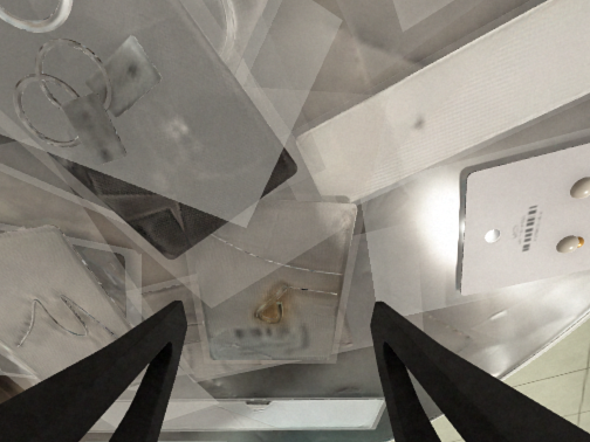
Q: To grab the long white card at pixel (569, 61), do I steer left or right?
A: Right.
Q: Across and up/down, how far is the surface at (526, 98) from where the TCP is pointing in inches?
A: Right: 2.9 inches; up: 3.0 inches.
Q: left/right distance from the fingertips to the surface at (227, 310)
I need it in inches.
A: Left: 0.9 inches.
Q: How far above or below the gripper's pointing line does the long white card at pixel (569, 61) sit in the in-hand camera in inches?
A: Up: 3.3 inches.
